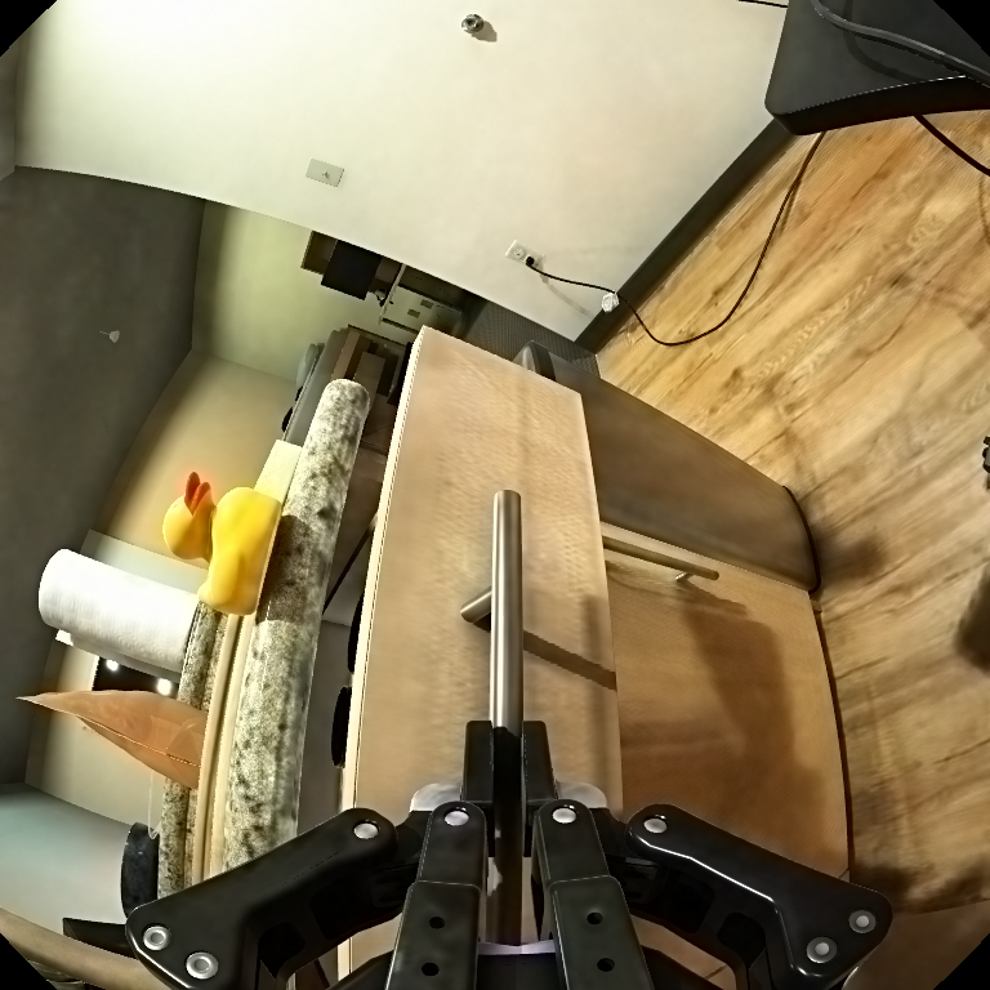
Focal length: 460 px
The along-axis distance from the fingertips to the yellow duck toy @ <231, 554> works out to 8.4 cm.
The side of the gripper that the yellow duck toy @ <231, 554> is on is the left.
